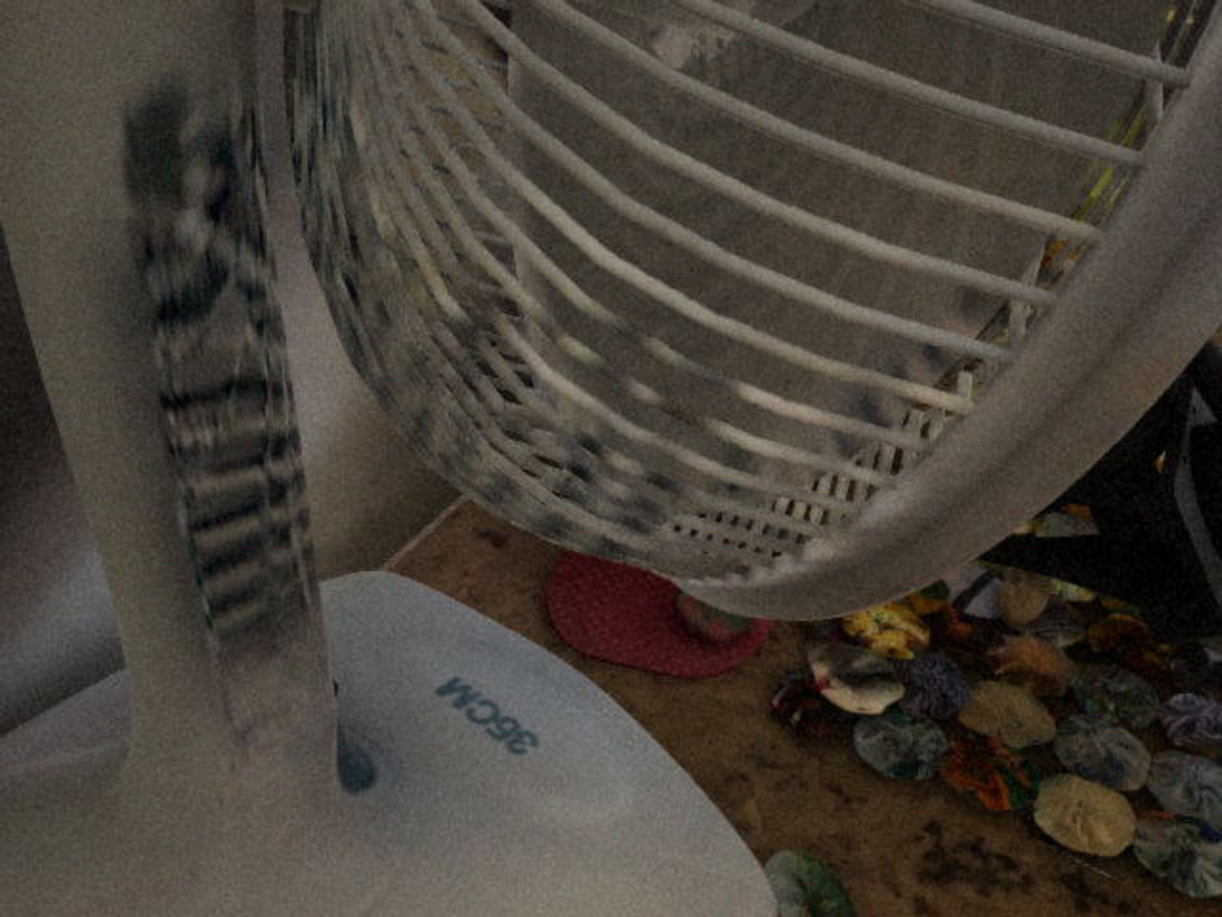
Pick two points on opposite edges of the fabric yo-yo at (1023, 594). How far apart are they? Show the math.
True size ≈ 2.3 cm
Edge pixels: (1014, 622), (1031, 571)
Size in the image = √((1031 - 1014)² + (622 - 571)²) = 54 px
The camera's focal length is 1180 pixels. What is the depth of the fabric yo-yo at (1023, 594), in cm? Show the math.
Depth = focal length · true size / size in the image = 1180 · 2.3 / 54 = 50.3 cm
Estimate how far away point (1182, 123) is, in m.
0.151
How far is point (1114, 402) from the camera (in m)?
0.175
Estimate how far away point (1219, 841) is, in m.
0.428
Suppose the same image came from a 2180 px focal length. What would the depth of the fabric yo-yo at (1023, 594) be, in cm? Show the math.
Depth = focal length · true size / size in the image = 2180 · 2.3 / 54 = 92.9 cm
